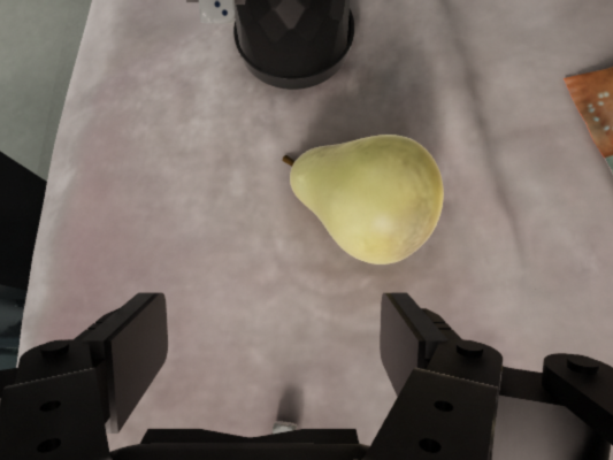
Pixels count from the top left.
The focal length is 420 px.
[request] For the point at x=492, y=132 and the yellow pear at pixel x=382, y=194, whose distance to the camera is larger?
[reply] point at x=492, y=132
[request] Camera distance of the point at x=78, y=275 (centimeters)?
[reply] 25.3
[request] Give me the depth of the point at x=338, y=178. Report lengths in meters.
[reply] 0.216
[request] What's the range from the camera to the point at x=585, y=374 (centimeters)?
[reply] 7.6
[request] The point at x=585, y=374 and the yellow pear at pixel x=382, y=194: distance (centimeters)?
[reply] 13.3
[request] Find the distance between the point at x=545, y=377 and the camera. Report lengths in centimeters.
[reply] 7.9
